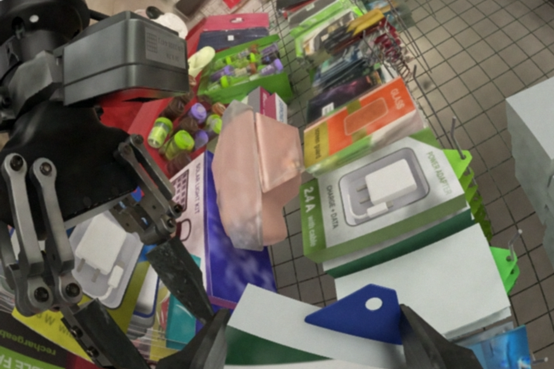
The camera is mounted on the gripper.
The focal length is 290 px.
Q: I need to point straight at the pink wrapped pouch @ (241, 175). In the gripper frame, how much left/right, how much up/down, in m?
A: 0.083 to the left and 0.027 down
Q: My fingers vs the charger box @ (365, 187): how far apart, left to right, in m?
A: 0.060 to the right
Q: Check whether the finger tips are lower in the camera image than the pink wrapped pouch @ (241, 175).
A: yes
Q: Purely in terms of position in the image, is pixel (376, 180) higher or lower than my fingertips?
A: higher
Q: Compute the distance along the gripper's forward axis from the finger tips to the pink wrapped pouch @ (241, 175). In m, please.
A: 0.297
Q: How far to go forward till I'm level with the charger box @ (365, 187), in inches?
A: 7.3
